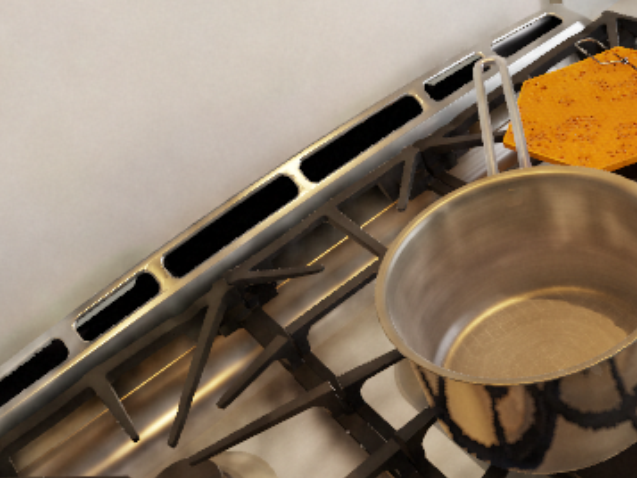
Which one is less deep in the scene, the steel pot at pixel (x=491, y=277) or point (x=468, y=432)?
point (x=468, y=432)

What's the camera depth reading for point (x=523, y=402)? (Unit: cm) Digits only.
38.1

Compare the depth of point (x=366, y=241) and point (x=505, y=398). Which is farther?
point (x=366, y=241)

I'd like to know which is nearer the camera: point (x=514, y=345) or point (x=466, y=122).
point (x=514, y=345)

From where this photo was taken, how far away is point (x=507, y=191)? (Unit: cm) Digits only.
49.2

